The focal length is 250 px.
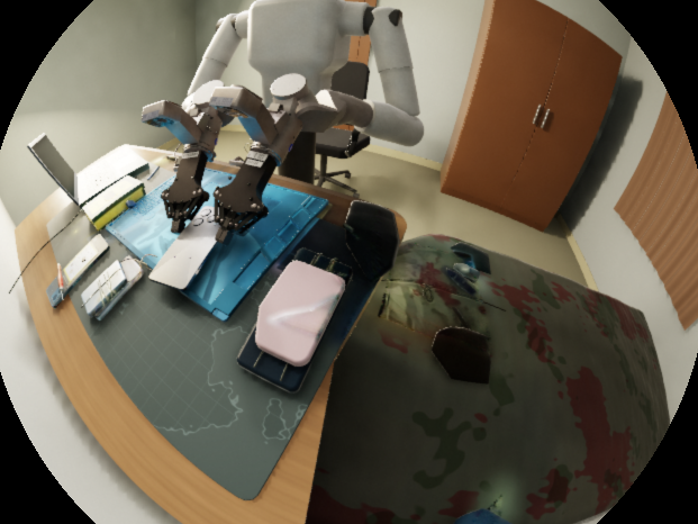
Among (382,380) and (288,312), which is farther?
(382,380)

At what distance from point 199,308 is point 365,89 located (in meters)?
1.857

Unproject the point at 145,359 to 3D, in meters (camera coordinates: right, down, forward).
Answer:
(-0.245, 0.118, 0.216)

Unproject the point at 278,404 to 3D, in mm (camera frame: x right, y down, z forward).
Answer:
(-71, 144, 218)

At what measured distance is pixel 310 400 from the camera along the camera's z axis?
0.225m

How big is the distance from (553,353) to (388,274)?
70.0cm

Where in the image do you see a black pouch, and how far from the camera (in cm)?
(373,255), 36.0 cm

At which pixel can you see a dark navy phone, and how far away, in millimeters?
(264, 360), 235 millimeters

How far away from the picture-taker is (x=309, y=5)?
13.91 inches

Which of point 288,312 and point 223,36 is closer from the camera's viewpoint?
point 288,312

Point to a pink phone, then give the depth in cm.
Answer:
(296, 315), 26.4 cm

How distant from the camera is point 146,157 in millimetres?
582

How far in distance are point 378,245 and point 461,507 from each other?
0.647 m

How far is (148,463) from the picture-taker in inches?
5.42

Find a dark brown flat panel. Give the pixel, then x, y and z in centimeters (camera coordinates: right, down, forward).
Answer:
(455, 360), at (29.0, 26.6, 60.1)

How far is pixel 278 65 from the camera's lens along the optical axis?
49.0 centimetres

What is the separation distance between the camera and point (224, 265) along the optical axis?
0.326 metres

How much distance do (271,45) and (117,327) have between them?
26.94 inches

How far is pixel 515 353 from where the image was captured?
65.0 cm

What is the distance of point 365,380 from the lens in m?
0.576

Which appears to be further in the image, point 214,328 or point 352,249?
point 352,249
